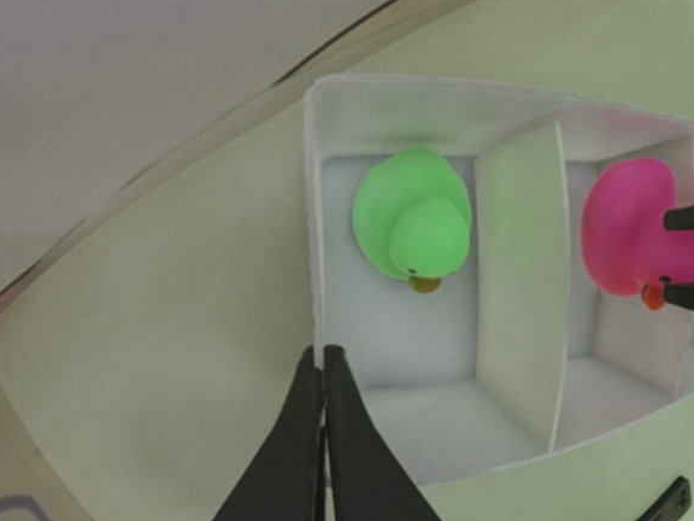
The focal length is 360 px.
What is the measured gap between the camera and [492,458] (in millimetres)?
100

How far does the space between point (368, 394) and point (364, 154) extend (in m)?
0.108

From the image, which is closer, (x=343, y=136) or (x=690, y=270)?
(x=690, y=270)

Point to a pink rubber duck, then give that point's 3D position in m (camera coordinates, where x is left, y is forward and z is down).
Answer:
(615, 258), at (-0.089, 0.098, 0.002)

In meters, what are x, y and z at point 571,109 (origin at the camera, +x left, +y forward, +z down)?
(-0.068, 0.088, -0.044)

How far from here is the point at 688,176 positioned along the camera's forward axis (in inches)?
3.75

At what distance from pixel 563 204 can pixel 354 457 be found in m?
0.085

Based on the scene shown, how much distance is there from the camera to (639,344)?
0.423 ft

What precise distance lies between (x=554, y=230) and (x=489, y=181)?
0.167ft

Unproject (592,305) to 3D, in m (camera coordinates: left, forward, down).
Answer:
(-0.133, 0.167, 0.028)

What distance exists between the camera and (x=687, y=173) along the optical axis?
9.6 centimetres

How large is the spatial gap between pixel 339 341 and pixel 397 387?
36mm

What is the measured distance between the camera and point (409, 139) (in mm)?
133

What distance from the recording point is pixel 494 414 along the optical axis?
128 mm

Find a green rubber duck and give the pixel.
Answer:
(398,199)

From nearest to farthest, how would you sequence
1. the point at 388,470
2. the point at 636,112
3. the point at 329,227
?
the point at 388,470 < the point at 636,112 < the point at 329,227

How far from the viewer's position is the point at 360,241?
0.141 m

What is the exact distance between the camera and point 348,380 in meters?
0.081

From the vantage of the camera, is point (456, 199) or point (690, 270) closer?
point (690, 270)
